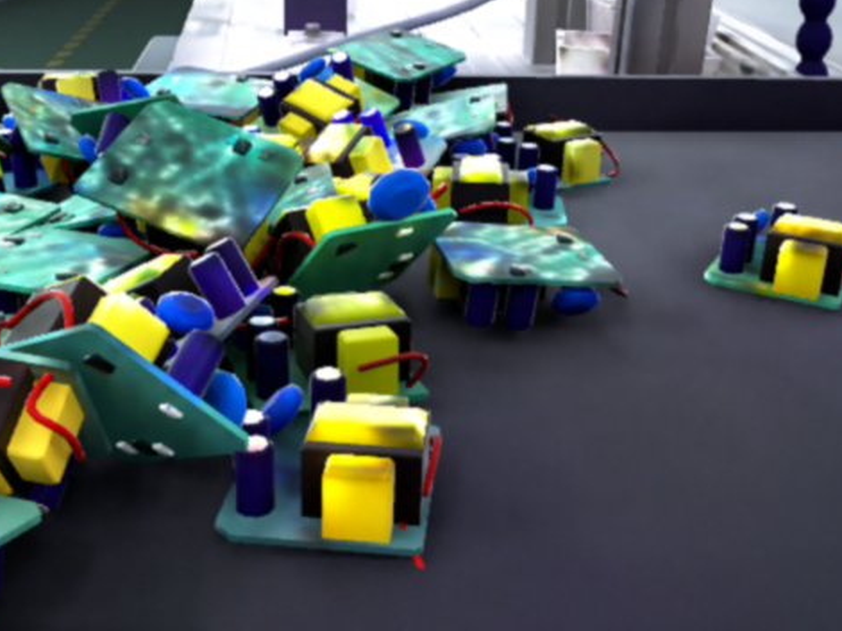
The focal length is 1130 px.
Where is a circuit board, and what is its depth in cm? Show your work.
Position in the image: (362, 462)
Edge pixels: (248, 449), (434, 475)
Span in the image = sqrt((434 - 248)^2 + (475 - 449)^2) = 188 px
Actual span ≈ 2.9 cm
Distance from the camera = focal length * actual span / span in the image = 1130 * 2.9 / 188 = 17.4 cm
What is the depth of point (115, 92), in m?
0.348
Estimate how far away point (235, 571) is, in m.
0.167
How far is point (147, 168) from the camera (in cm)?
23.5
